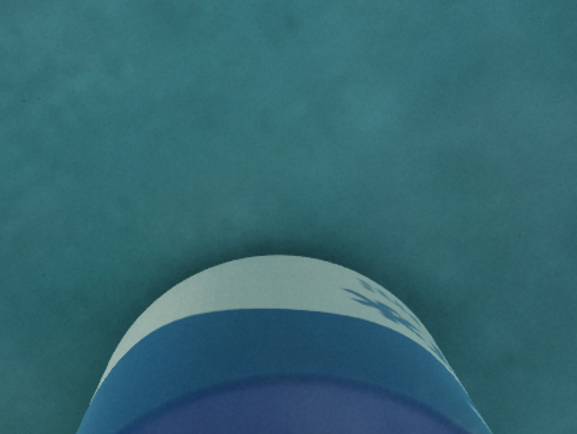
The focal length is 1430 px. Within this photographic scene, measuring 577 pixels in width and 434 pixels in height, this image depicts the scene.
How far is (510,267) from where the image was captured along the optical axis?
0.849 ft

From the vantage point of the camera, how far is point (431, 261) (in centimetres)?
25.8

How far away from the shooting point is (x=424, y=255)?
0.258m

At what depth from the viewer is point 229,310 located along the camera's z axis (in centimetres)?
20.0

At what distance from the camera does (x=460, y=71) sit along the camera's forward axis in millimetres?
255

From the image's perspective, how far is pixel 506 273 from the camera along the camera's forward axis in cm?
25.9

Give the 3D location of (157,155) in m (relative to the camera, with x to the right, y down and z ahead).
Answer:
(-0.023, -0.011, 0.255)

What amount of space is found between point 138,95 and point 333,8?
3.8 centimetres

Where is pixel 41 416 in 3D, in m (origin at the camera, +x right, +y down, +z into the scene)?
(-0.045, 0.036, 0.260)

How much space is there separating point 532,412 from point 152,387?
11.2 cm

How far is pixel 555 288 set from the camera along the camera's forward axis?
260 mm

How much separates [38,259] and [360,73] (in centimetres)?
6.6

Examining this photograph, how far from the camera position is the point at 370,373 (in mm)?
163

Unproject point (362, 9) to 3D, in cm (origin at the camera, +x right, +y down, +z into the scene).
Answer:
(1.3, -3.7, 25.3)

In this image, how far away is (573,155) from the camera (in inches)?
10.11
